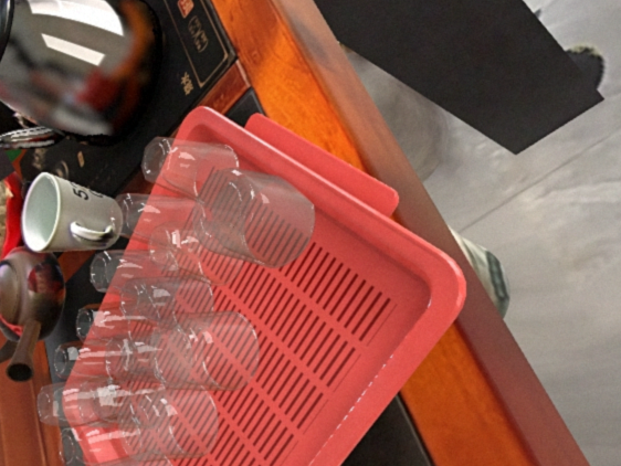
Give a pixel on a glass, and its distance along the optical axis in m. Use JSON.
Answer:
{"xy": [222, 343], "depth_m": 0.320}

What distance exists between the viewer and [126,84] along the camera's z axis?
466 millimetres

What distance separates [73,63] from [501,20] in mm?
514

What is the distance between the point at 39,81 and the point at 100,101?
56 mm

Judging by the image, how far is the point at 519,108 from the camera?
3.071ft

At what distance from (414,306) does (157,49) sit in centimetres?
34.7

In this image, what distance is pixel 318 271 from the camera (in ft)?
1.075

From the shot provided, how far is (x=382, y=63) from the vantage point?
2.276ft

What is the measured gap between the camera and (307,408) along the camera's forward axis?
1.042 ft

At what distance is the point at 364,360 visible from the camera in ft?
0.994

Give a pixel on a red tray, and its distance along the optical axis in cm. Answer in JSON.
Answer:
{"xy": [344, 322], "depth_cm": 31.3}

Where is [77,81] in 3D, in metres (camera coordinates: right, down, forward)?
(-0.204, -0.135, 0.436)

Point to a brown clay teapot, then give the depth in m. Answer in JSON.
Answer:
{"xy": [43, 271], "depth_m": 0.525}

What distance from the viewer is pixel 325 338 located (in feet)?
1.044

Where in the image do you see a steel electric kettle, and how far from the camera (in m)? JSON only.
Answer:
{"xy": [105, 54], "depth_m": 0.444}

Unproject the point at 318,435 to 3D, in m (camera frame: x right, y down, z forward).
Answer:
(0.003, 0.119, 0.311)

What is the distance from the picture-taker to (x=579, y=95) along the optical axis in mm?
978
